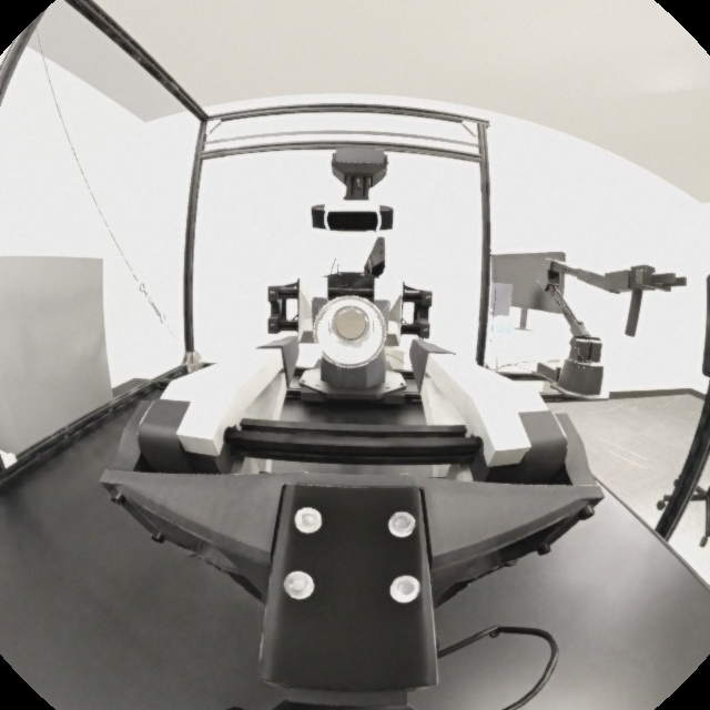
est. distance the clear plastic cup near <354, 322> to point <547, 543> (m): 0.179
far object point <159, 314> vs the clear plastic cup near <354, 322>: point <159, 314>
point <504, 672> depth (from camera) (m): 0.110
